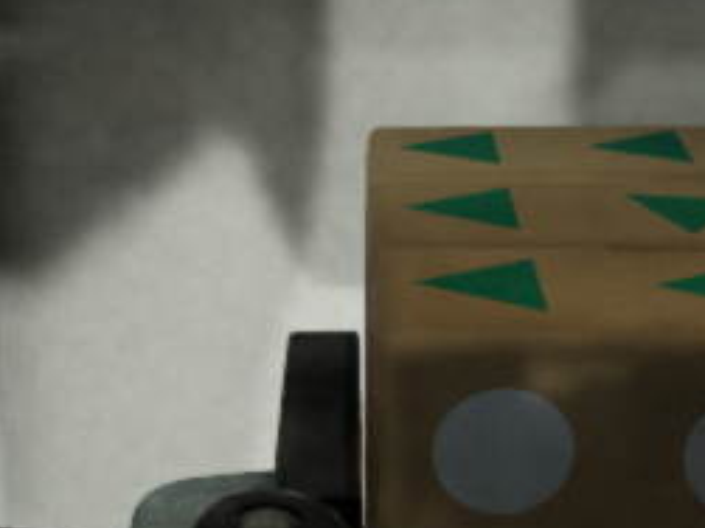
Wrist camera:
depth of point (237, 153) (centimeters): 22.8
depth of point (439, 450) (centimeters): 11.9
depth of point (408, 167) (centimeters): 15.4
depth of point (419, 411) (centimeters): 11.8
